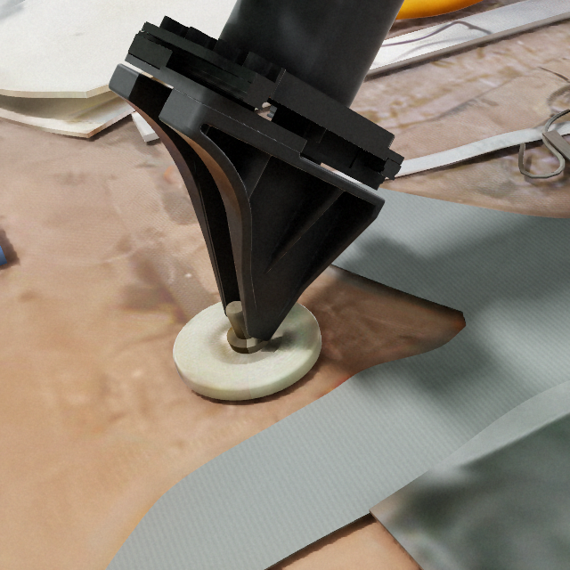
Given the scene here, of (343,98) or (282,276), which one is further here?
(282,276)

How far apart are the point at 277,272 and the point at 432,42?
32.8 centimetres

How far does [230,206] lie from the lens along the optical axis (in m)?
0.338

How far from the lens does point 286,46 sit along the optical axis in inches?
12.49

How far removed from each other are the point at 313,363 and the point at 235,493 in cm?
7.4

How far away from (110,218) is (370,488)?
0.257m

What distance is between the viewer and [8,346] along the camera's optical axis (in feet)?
1.407

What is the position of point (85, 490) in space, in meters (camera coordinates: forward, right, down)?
(0.346, -0.077, 0.079)

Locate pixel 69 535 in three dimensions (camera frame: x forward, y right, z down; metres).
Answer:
(0.329, -0.079, 0.092)

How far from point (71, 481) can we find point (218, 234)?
0.377 feet

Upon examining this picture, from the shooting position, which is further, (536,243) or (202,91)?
(536,243)

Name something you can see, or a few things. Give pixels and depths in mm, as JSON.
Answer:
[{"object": "metal ruler", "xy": [521, 11], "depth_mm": 655}, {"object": "loose looped trimming", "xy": [544, 130], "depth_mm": 502}, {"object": "thin white curved strip", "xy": [416, 166], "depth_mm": 503}]

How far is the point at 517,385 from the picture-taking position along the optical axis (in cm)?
35.0

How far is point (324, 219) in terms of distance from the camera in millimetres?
371

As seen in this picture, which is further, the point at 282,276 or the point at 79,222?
the point at 79,222

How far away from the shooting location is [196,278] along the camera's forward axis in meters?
0.451

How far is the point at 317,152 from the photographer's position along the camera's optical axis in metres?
0.337

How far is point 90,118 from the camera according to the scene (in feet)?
2.025
